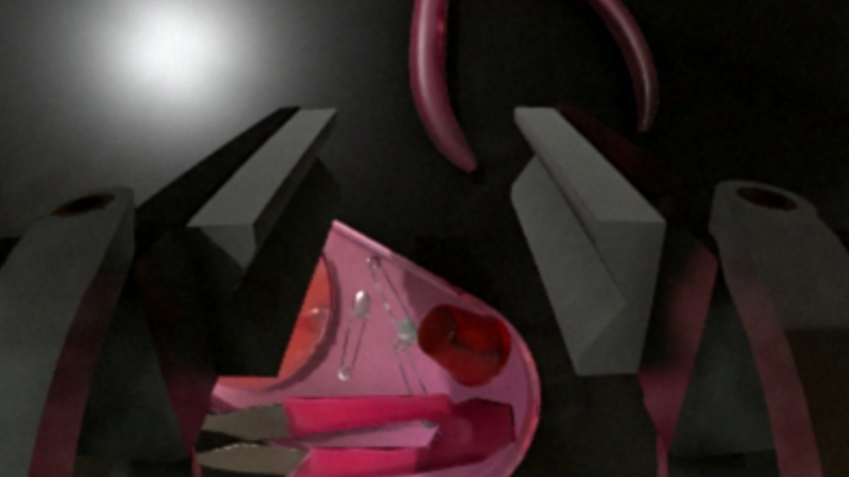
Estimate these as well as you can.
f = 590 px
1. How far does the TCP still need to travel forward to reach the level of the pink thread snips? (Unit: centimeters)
1.1 cm
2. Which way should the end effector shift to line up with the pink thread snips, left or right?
Right
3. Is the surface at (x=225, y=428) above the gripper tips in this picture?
No
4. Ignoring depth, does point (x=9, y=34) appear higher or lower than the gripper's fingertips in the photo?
Higher
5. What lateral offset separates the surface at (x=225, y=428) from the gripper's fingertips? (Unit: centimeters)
Left: 5.8 cm
